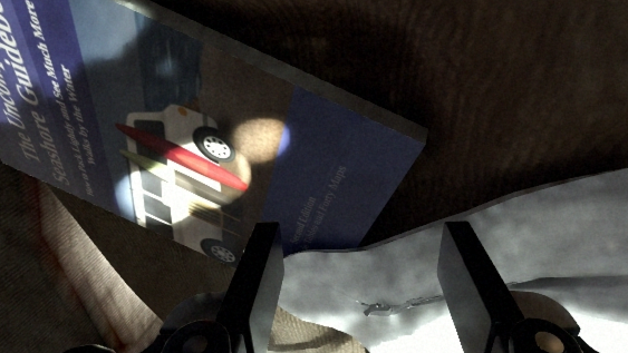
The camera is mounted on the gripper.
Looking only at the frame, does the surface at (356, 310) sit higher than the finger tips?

nope

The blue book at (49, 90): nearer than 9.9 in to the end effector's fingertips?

yep

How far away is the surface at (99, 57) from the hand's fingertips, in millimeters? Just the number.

131

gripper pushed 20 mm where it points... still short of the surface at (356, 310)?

yep

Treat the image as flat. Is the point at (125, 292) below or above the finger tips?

below

